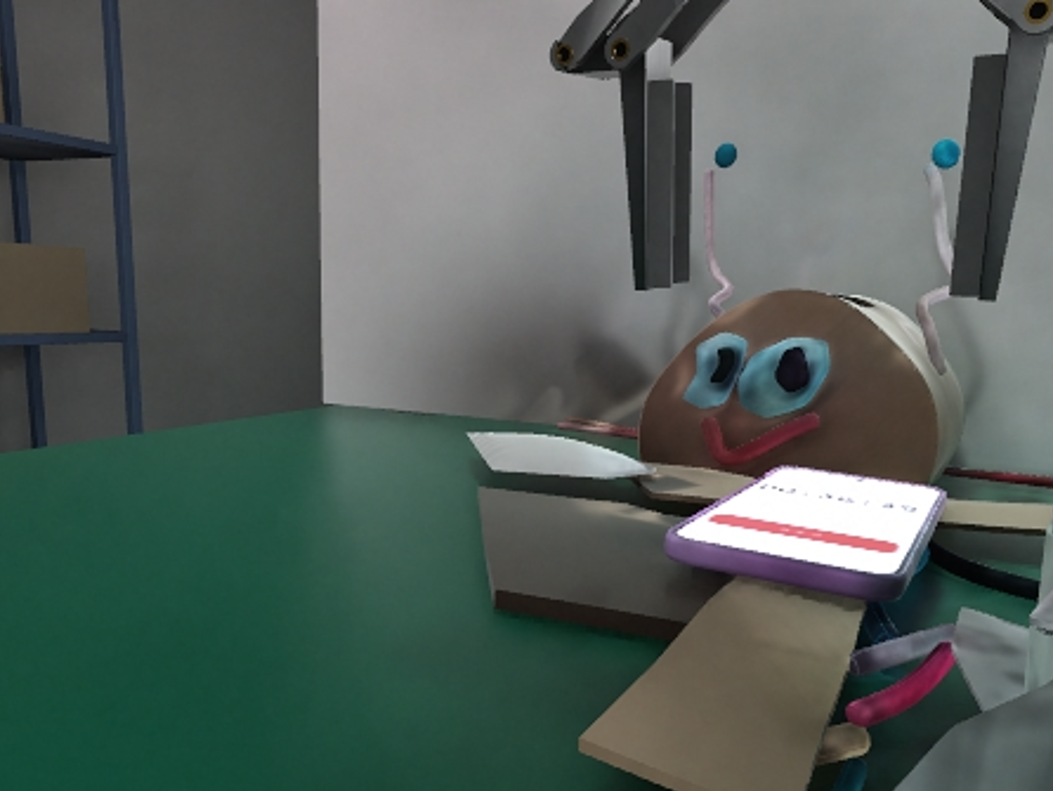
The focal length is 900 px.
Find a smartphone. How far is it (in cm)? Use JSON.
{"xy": [794, 515], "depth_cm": 32.9}
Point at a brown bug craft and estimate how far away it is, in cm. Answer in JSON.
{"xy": [759, 419], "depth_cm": 46.5}
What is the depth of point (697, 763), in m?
0.173
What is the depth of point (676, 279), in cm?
29.6
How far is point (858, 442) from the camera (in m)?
0.446
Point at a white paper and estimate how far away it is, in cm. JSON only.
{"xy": [546, 454], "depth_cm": 44.7}
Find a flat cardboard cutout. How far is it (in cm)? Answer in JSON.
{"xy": [759, 643], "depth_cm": 23.2}
